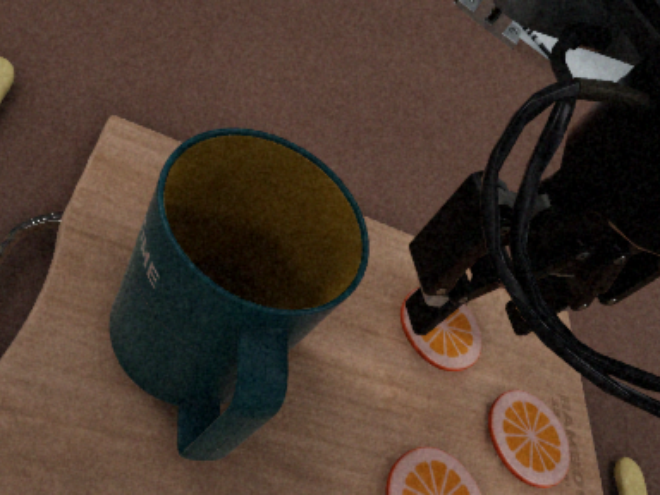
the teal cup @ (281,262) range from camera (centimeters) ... 28.7
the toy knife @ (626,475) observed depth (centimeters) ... 38.8
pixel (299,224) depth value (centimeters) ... 27.1
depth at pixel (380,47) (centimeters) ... 55.3
